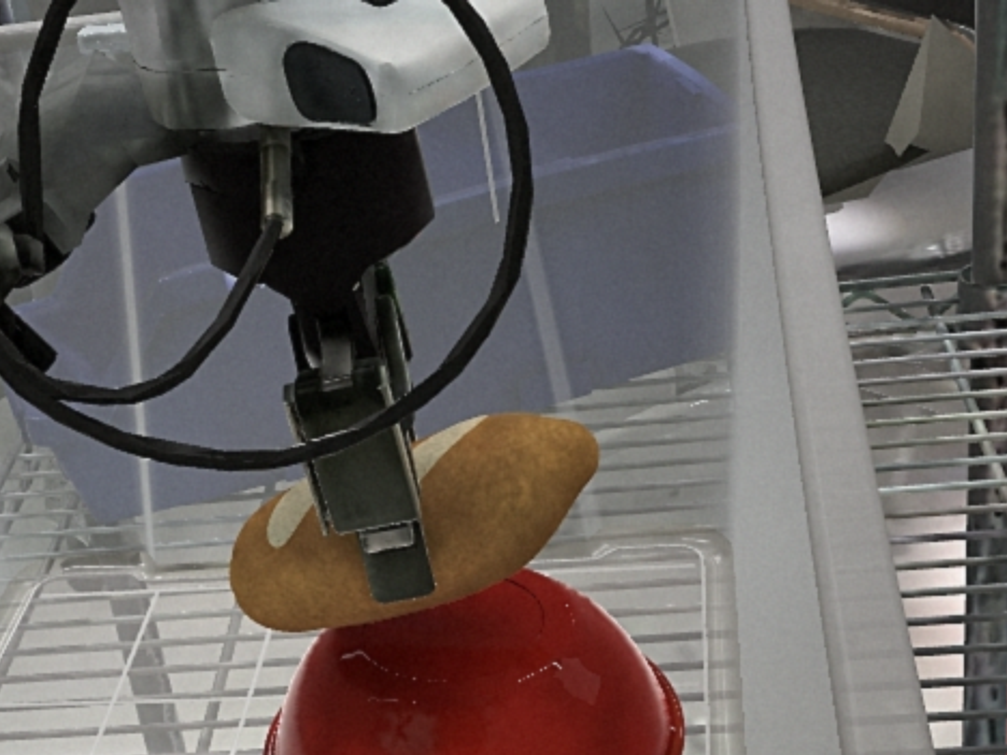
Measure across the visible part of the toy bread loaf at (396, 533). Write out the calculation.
Actual size ≈ 13.7 cm
Endpoints: (232, 593), (599, 460)
Size in pixels = sqrt((599 - 232)^2 + (593 - 460)^2) = 390 px
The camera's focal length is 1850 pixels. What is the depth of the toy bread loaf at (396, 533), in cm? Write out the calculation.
Distance from the camera = focal length * actual size / size in pixels = 1850 * 13.7 / 390 = 65.0 cm
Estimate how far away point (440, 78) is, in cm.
50.0
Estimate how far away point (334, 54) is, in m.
0.504
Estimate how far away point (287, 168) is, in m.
0.527
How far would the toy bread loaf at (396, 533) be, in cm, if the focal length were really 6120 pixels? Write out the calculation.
Distance from the camera = focal length * actual size / size in pixels = 6120 * 13.7 / 390 = 215.0 cm
